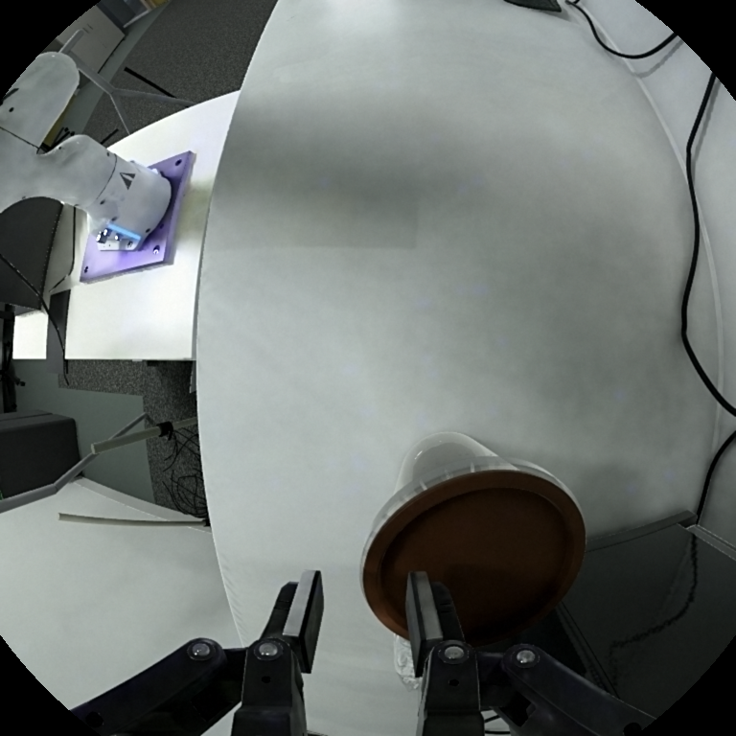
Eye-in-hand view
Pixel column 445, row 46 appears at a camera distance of 229 millimetres.
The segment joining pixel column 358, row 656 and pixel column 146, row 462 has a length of 1543 millimetres.
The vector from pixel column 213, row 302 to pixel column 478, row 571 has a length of 282 millimetres.
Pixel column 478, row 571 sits 108 millimetres from the camera.
